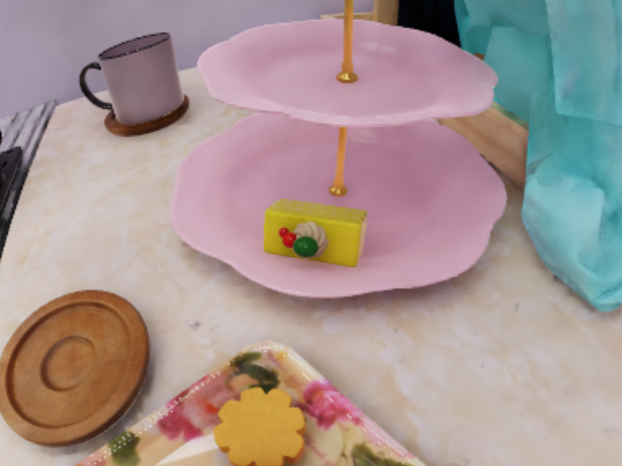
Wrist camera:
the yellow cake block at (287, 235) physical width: 0.064 metres
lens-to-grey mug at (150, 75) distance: 0.394 metres
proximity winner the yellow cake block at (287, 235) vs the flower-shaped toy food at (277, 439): the flower-shaped toy food
